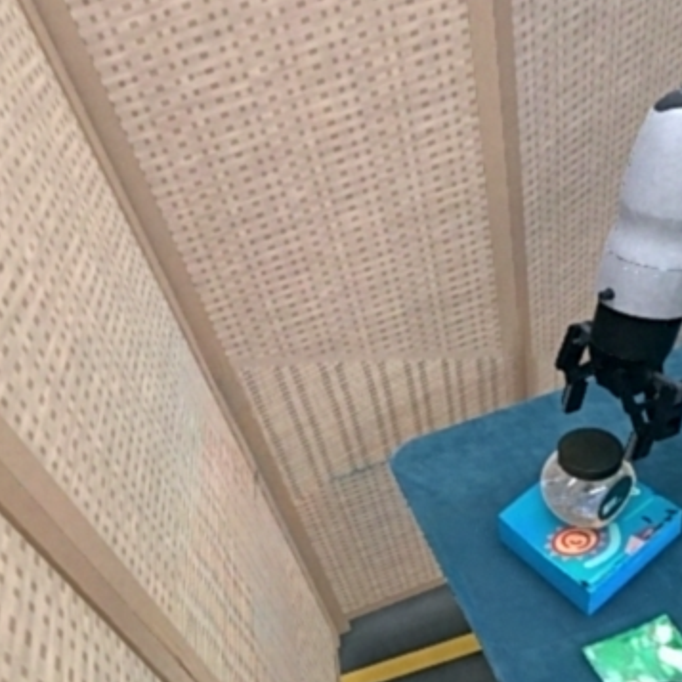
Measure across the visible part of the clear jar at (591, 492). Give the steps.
Physical size ≈ 9.7 cm
Endpoints: (540, 485), (628, 497)
Size in pixels = √((628 − 540)² + (497 − 485)²) = 89 px
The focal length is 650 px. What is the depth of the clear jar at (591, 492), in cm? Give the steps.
Distance from the camera = focal length × physical size / size in pixels = 650 × 9.7 / 89 = 70.8 cm
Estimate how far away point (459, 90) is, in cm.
83.3
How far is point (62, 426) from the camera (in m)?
0.529
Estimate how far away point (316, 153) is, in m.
0.847
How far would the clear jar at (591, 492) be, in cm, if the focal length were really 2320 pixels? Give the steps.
Distance from the camera = focal length × physical size / size in pixels = 2320 × 9.7 / 89 = 252.9 cm
